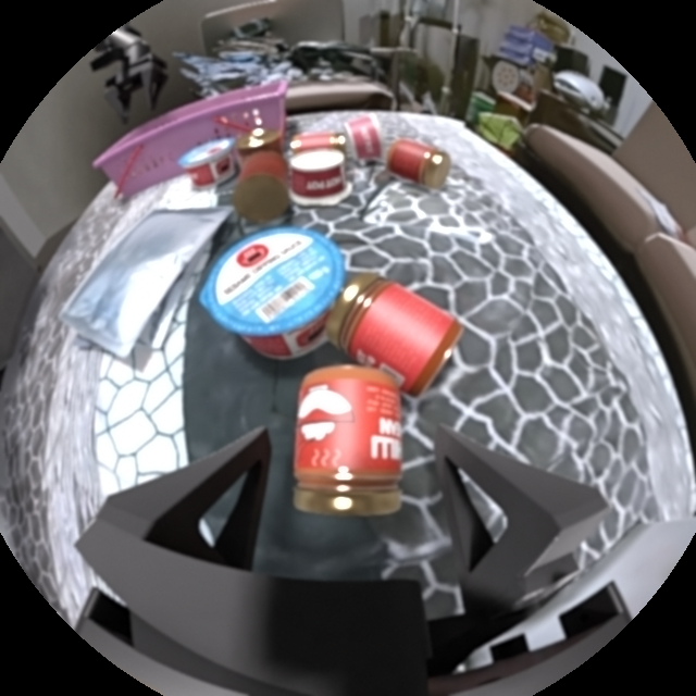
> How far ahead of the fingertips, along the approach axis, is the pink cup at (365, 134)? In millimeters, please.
About 245 mm.
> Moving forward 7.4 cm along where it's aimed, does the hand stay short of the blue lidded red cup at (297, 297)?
No.
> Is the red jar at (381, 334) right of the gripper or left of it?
Right.
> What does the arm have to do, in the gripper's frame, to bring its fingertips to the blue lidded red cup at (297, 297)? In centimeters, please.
2.8 cm left, then 5.2 cm up, then 4.4 cm forward.
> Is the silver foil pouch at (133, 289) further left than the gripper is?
Yes.
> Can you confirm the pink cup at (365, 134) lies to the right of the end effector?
Yes.
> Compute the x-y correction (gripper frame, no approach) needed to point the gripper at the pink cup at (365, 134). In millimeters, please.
18 mm right, then 222 mm up.
